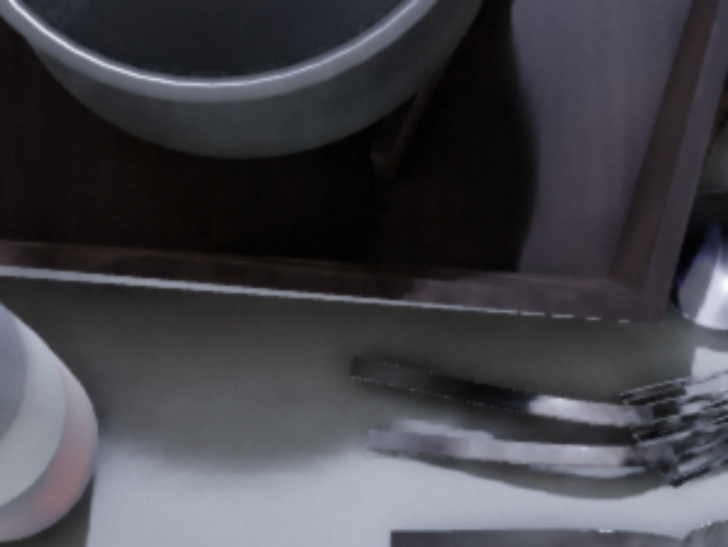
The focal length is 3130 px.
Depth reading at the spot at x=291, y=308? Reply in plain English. By my estimate, the spot at x=291, y=308 is 118.1cm from the camera.
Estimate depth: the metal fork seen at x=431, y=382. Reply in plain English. The scene depth at the metal fork seen at x=431, y=382 is 116.3cm.
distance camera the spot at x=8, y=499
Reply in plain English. Looking through the camera, the spot at x=8, y=499 is about 108.4cm away.
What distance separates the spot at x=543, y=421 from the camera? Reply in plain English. Measured from the camera, the spot at x=543, y=421 is 116.7cm away.
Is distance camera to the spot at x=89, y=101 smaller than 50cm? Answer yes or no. No.
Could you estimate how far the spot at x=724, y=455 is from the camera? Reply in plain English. The camera is separated from the spot at x=724, y=455 by 115.7cm.
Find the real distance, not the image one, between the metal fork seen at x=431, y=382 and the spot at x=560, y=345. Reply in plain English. Going straight from the metal fork seen at x=431, y=382 to the spot at x=560, y=345 covers 5.1cm.
